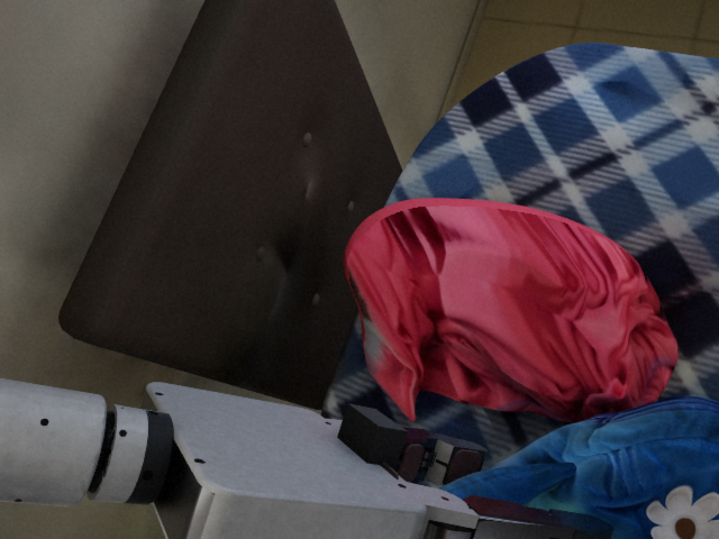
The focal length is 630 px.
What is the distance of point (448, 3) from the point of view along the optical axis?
1.455m

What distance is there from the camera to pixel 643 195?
1.983 ft

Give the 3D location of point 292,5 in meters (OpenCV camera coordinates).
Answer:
(-0.064, -0.254, 0.604)

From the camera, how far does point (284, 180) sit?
0.689m

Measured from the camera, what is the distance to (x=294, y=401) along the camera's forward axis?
90.9cm

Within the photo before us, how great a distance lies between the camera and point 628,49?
0.653 m

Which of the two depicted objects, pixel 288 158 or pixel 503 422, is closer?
pixel 503 422

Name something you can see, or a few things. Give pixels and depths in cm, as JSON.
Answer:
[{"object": "coral pink crumpled garment", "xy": [537, 302], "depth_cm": 55.6}]

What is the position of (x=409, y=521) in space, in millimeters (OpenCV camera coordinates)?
(25, 128, 320)

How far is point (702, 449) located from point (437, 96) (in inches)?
49.18

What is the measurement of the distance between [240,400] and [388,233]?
0.889 feet

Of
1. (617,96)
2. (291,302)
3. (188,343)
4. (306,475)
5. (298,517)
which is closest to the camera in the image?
(298,517)

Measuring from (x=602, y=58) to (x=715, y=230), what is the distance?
21.3 centimetres

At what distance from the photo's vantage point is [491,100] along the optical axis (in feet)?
2.211

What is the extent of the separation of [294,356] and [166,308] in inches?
12.68

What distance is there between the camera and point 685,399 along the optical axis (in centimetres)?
47.3

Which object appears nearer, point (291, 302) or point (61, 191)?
point (61, 191)

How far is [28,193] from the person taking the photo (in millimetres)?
522
